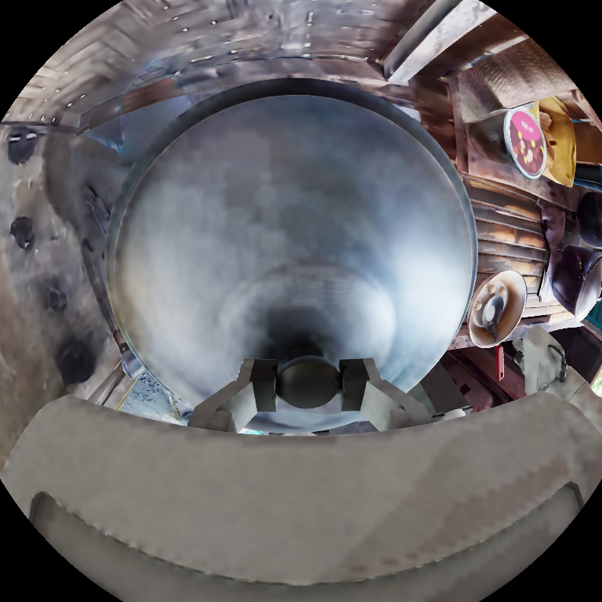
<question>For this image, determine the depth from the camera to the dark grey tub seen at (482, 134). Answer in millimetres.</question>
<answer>246 mm</answer>
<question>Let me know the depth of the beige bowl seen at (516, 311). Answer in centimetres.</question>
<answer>42.0 cm</answer>
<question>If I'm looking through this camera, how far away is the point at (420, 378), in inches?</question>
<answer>6.3 in</answer>
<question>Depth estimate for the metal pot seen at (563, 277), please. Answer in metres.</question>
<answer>0.367 m</answer>
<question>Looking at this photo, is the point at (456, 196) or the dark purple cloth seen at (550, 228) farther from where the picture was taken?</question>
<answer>the dark purple cloth seen at (550, 228)</answer>
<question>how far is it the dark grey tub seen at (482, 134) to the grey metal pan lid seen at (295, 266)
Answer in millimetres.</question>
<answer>423 mm</answer>
